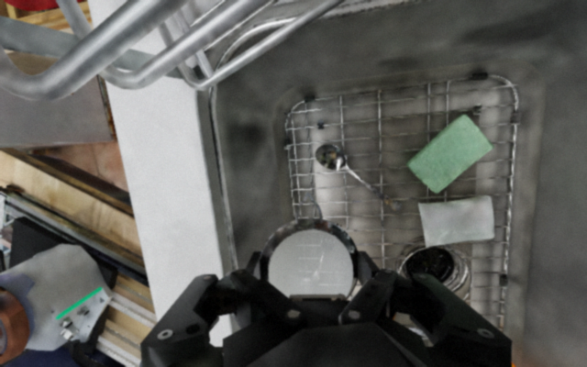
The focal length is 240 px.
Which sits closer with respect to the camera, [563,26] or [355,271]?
[355,271]

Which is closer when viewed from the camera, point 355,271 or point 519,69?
point 355,271

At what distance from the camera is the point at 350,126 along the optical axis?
412mm

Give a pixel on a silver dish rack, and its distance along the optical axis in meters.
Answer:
(22, 36), 0.101 meters

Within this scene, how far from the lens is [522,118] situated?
35.3 cm

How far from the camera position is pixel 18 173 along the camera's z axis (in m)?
0.526

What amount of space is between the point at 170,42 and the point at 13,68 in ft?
0.350

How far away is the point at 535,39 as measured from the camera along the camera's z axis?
26.9 cm

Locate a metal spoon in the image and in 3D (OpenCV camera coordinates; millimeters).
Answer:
(328, 154), at (60, -49, 401)

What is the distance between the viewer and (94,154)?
52.86 inches

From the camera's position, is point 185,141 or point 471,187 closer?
point 185,141

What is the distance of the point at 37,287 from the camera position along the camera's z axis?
0.390 m

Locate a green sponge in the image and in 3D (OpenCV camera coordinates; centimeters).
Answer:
(464, 138), at (25.8, -6.8, 35.6)

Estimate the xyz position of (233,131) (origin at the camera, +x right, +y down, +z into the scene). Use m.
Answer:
(-0.067, -0.058, 0.265)

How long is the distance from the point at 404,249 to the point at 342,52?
0.359 meters

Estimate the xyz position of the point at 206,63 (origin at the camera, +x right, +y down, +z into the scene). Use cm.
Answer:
(-6.3, -8.7, 17.2)

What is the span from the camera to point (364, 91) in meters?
0.388

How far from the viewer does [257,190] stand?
1.050 ft

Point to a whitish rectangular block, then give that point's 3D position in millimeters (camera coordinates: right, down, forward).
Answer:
[436,226], at (229, 69, 380)

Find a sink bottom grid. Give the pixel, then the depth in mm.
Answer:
[475, 108], 354 mm

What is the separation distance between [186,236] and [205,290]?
12.3 cm

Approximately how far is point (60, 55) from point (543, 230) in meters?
0.538
